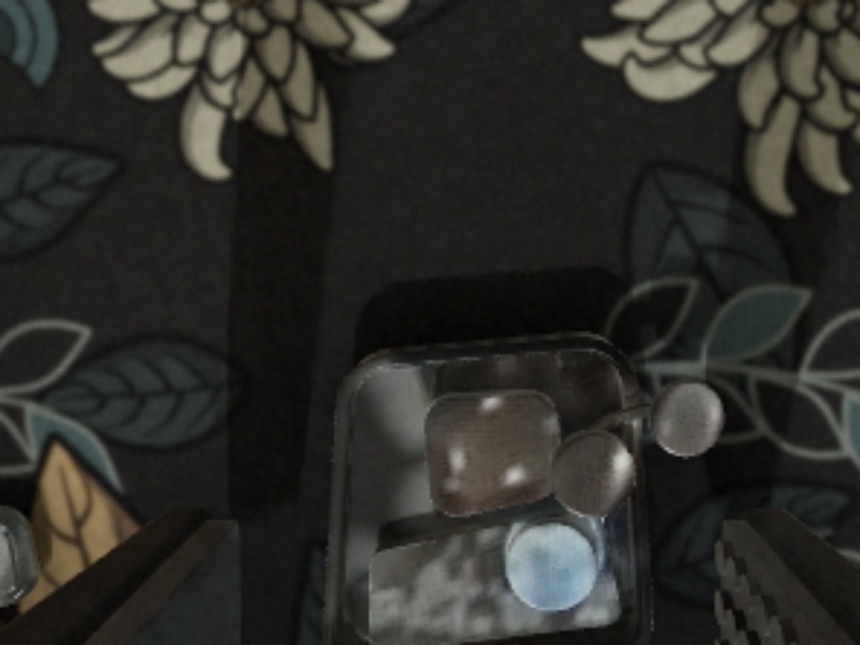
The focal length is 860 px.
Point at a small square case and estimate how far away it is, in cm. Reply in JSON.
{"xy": [460, 576], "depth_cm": 9.3}
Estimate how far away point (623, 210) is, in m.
0.10
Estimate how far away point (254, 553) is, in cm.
9.9
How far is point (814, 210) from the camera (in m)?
0.10
